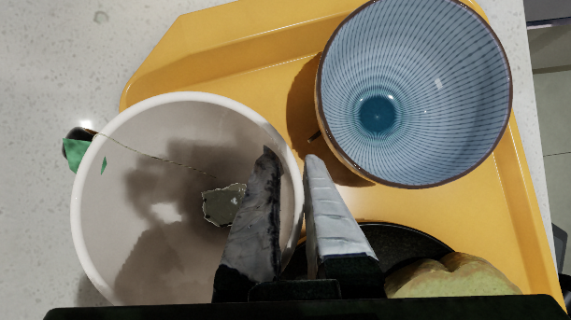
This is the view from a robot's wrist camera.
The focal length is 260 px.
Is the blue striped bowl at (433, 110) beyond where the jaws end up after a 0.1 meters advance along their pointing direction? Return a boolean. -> false
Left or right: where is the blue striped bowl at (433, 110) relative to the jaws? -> Right.
